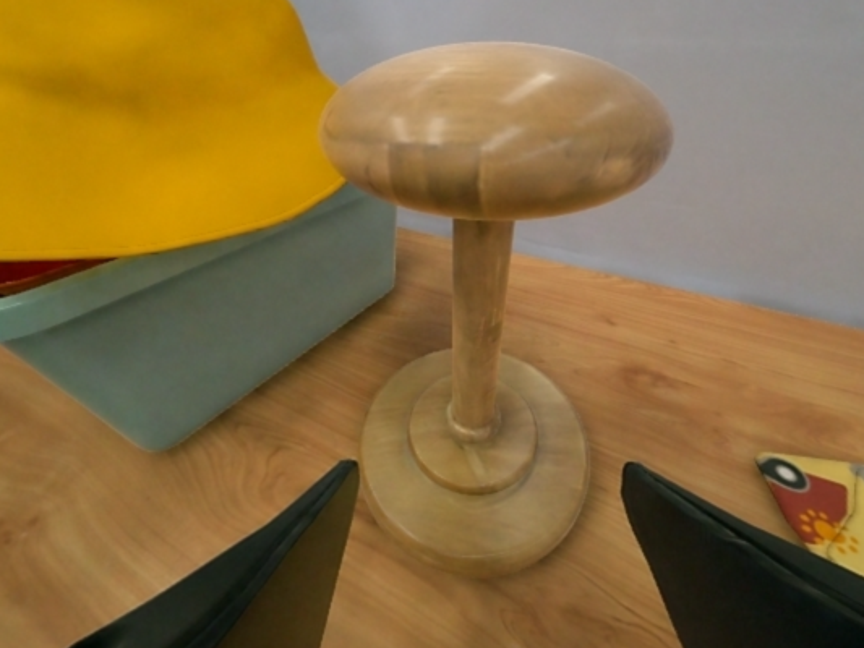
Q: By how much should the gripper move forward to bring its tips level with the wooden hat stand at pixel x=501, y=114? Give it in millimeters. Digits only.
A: 28
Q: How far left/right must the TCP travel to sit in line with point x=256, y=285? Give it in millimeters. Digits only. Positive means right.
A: -144
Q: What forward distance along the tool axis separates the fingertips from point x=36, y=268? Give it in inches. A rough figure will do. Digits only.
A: 4
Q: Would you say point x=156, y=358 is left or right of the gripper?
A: left
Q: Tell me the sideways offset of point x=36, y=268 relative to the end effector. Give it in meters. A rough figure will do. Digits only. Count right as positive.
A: -0.22
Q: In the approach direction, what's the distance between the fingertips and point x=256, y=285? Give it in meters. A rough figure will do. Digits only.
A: 0.14
